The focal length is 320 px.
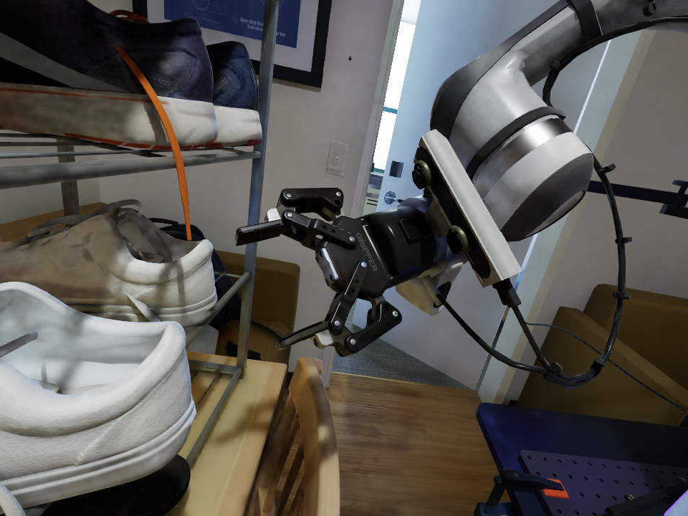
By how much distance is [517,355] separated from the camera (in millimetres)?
1534

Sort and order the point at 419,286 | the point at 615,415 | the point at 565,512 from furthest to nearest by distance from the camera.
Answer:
the point at 615,415 → the point at 565,512 → the point at 419,286

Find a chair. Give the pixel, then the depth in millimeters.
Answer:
[324,466], 375 millimeters

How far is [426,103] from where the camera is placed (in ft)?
5.637

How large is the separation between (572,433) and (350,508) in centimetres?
91.6

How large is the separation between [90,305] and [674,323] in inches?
75.62

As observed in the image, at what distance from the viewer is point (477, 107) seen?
0.294 metres

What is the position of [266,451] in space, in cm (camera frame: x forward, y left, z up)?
(61.8, 14.0, -36.2)

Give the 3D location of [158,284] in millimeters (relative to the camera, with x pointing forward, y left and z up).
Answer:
(351, 190, -28)

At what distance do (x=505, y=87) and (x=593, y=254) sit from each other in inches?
57.16

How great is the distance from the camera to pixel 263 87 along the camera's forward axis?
0.458m

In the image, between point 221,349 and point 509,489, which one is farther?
point 221,349

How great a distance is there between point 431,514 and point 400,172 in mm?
1604

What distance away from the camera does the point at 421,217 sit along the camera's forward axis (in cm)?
29.5

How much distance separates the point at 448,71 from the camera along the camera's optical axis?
161.9 centimetres

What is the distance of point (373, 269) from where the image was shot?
289mm

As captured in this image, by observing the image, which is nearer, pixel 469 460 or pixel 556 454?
pixel 556 454

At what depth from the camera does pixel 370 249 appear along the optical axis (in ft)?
0.972
